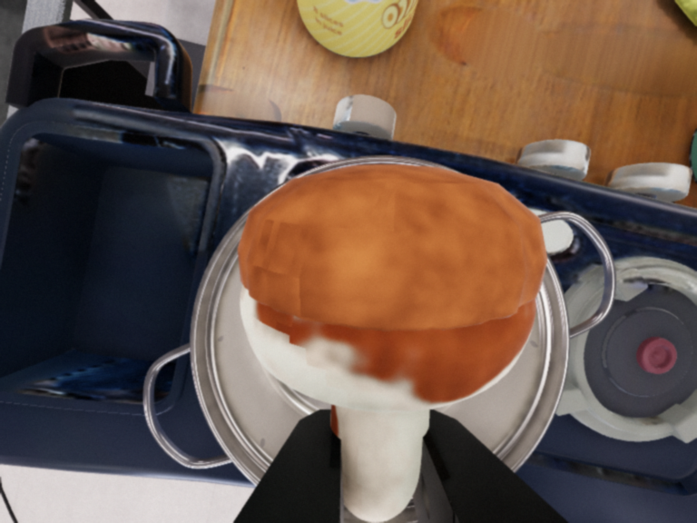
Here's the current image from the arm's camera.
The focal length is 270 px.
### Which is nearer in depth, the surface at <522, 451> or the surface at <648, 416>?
surface at <522, 451>

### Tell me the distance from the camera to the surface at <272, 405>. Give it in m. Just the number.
0.092

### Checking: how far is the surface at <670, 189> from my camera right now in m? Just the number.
0.118

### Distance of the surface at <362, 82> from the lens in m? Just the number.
0.149

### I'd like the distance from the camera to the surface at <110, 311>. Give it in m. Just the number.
0.140

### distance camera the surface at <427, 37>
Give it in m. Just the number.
0.149

